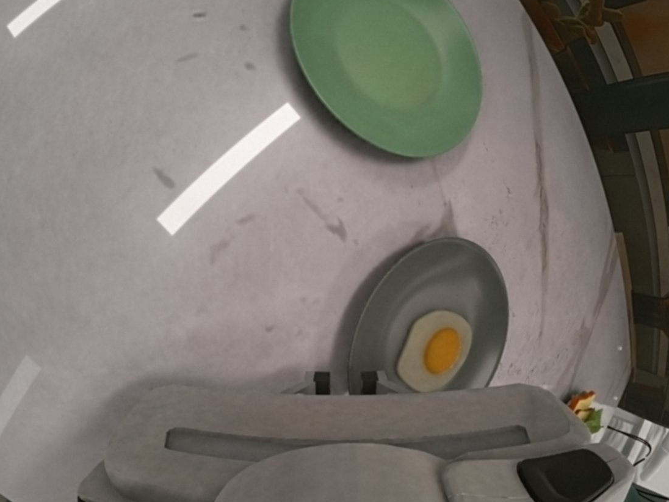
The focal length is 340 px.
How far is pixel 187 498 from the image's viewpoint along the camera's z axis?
0.08 meters

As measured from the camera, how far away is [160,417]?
0.397 ft

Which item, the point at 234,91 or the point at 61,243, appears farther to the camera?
the point at 234,91

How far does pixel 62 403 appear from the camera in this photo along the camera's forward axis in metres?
0.16

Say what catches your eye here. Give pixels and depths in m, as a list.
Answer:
- green plate (382, 85): 0.235 m

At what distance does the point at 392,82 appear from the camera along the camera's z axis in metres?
0.24

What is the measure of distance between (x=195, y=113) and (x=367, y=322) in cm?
17.7

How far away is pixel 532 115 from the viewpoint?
33.5 centimetres

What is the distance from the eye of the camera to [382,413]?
5.22 inches

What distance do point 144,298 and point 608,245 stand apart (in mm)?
674

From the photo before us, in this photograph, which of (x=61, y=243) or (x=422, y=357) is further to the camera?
(x=422, y=357)

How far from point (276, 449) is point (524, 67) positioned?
17.44 inches

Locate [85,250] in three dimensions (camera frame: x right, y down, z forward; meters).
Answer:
(-0.145, -0.001, 0.163)

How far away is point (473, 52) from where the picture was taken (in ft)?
0.84

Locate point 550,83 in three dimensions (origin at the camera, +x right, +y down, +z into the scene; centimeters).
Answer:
(28.8, -22.6, 35.7)

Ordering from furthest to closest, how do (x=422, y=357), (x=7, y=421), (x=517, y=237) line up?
1. (x=517, y=237)
2. (x=422, y=357)
3. (x=7, y=421)

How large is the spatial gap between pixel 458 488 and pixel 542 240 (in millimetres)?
374

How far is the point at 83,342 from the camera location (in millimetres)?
164
